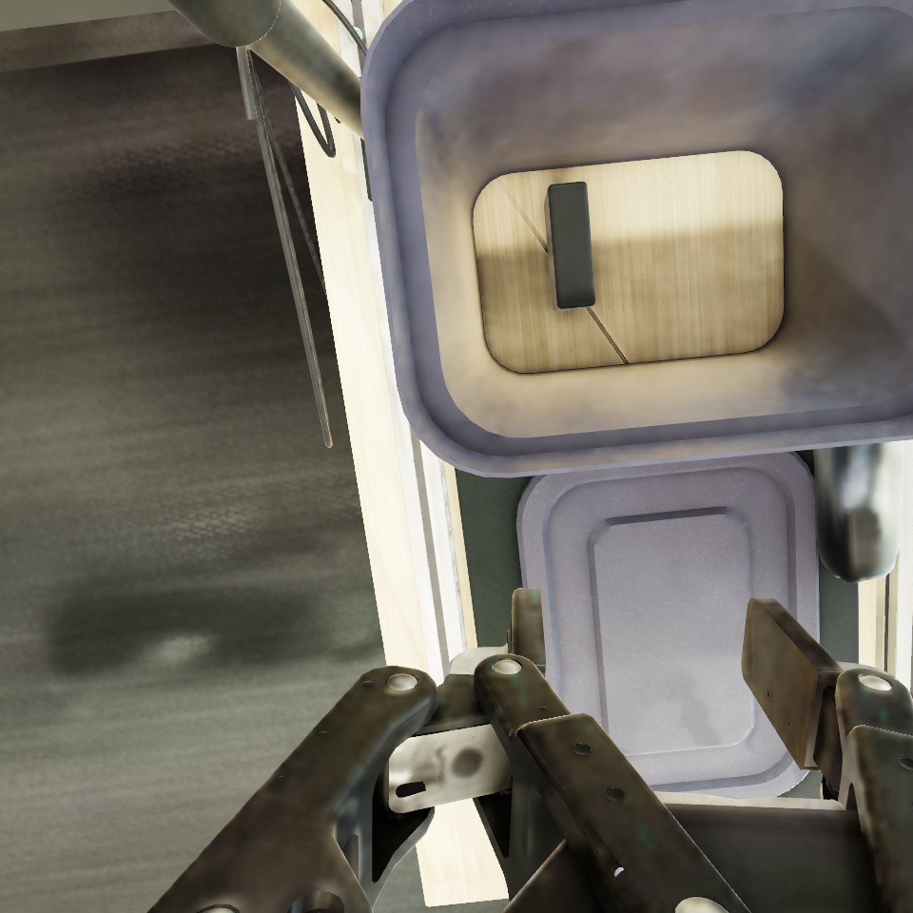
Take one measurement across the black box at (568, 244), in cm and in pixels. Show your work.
Physical size ≈ 9.9 cm
Edge pixels: (564, 182), (573, 309)
Apparent size = √((573 − 564)² + (309 − 182)²) = 127 px
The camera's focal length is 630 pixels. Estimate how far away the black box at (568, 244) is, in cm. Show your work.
Distance = focal length × physical size ÷ apparent size = 630 × 9.9 ÷ 127 = 49.1 cm
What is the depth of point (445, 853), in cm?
70.6
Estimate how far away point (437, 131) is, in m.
0.432
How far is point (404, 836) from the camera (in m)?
0.104
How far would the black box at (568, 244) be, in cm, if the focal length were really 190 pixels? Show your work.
Distance = focal length × physical size ÷ apparent size = 190 × 9.9 ÷ 127 = 14.8 cm
